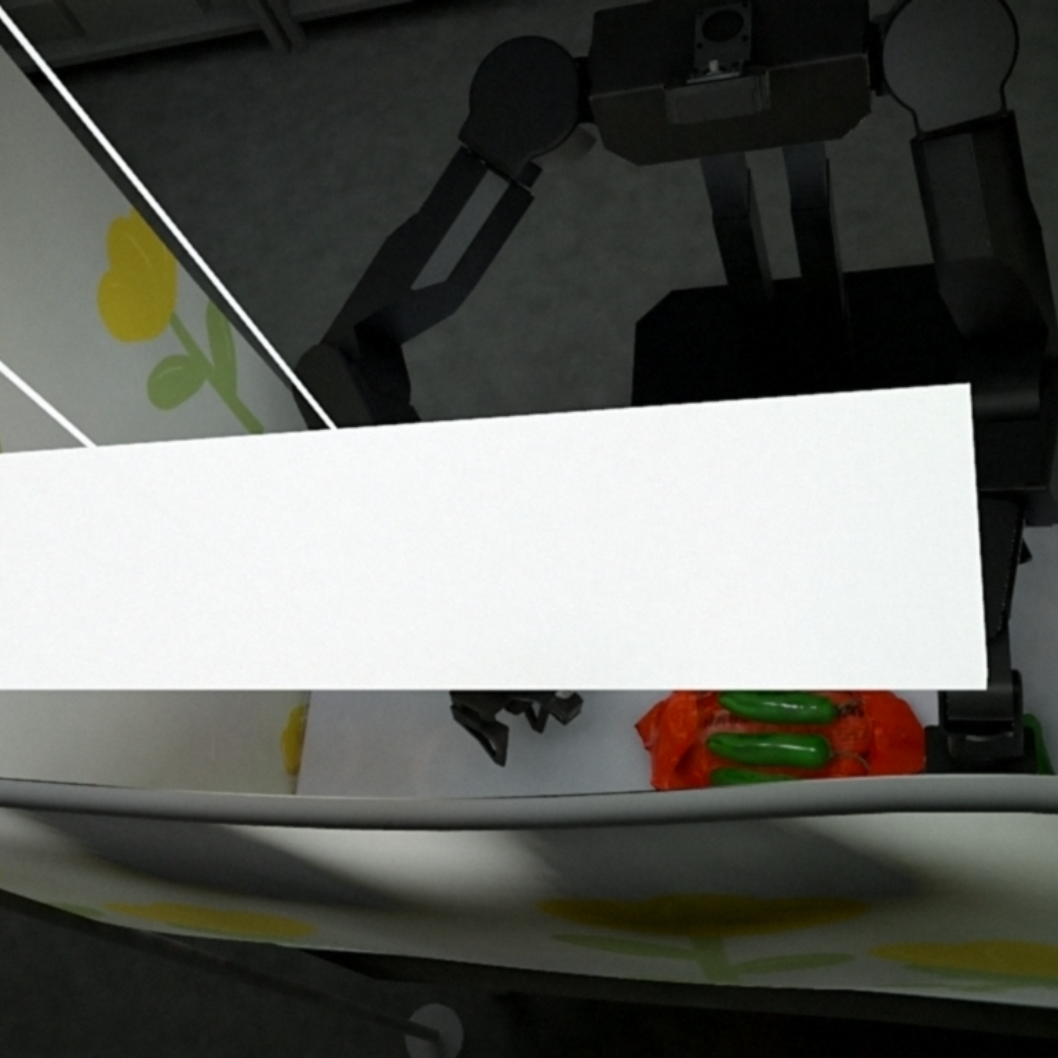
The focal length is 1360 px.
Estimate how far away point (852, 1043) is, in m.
2.033
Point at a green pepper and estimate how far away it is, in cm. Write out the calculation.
Position in the image: (781, 751)
Edge pixels: (708, 749), (848, 752)
Size in pixels = √((848 − 708)² + (752 − 749)²) = 140 px
Real size ≈ 14.9 cm
Depth = focal length × real size ÷ size in pixels = 1360 × 14.9 ÷ 140 = 144.7 cm
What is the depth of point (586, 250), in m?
2.819
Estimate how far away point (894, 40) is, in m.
1.249
